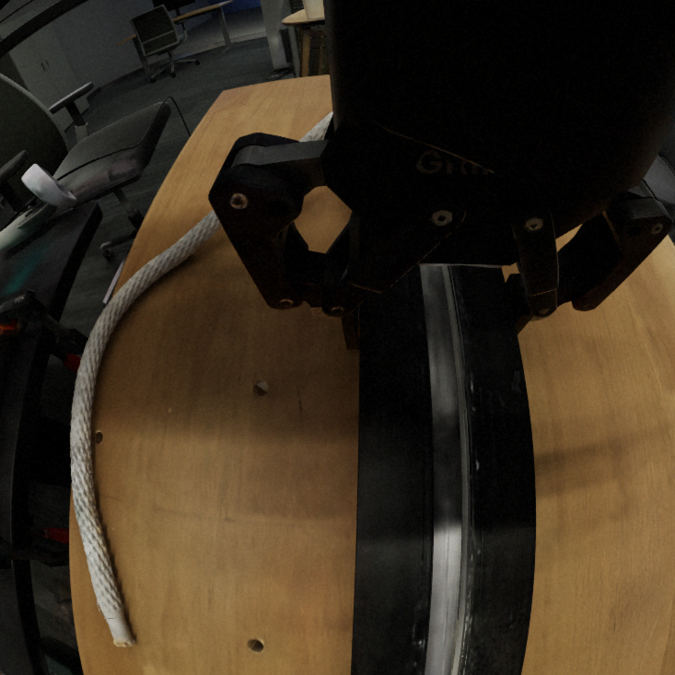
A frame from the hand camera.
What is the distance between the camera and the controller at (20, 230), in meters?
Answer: It's roughly 0.288 meters from the lens.
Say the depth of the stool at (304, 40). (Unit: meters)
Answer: Around 0.783 meters.
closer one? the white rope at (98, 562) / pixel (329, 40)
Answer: The nearer one is pixel (329, 40).
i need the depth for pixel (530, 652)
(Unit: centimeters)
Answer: Maybe 10.5 centimeters.
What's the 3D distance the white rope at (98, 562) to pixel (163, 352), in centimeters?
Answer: Just about 15.5 centimeters.
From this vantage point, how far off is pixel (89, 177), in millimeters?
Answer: Estimated at 674 millimeters.
